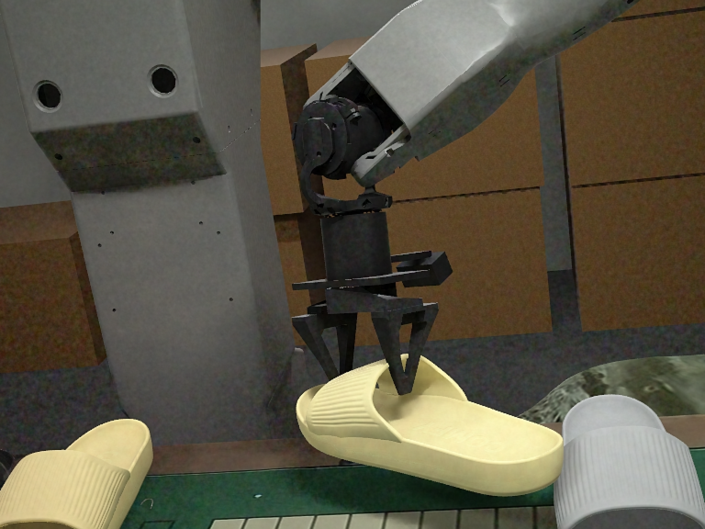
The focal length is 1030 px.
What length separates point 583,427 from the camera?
0.918 metres

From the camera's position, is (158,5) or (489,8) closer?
(489,8)

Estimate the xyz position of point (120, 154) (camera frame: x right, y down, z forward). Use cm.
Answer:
(-23.9, -11.3, 105.5)

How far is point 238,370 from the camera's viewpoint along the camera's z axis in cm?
114.8

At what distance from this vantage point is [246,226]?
1.120 metres

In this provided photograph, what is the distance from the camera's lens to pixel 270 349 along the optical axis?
3.840 feet

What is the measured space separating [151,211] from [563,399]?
534 mm

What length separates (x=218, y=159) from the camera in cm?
106.0

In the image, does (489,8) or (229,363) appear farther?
(229,363)

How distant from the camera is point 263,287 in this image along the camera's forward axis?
1.169m

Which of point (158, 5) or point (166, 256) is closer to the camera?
point (158, 5)

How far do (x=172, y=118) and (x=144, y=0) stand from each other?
4.52 inches

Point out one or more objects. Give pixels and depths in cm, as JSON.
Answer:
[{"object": "yellow slipper", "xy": [378, 428], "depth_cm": 82.0}]

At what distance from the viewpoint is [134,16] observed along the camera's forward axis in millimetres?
979

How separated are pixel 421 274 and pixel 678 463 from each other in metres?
0.253

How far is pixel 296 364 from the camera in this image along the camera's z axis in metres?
1.489

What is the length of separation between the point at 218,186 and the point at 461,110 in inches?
12.76

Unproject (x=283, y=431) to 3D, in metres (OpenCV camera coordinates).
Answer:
(-0.083, 0.200, 1.231)
